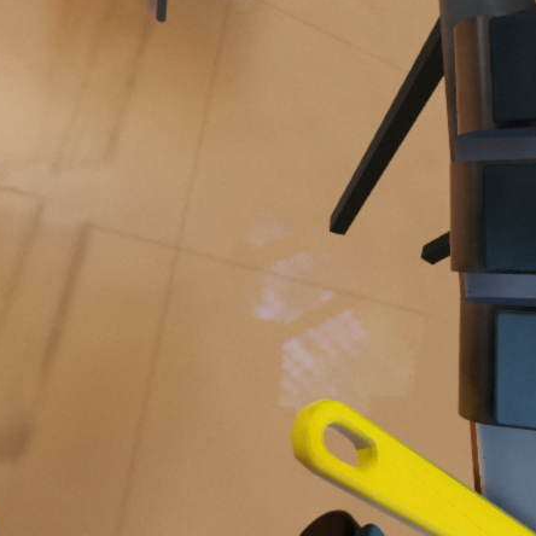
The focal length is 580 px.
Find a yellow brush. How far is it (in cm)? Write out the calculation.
Position in the image: (398, 483)
Opposite edges: (390, 516), (428, 459)
Apparent size = √((428 − 390)² + (516 − 459)²) = 69 px
Actual size ≈ 1.4 cm
Distance = focal length × actual size / apparent size = 580 × 1.4 / 69 = 11.8 cm
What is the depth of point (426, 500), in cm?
12.8
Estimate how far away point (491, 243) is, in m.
0.122
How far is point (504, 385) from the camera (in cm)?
11.6
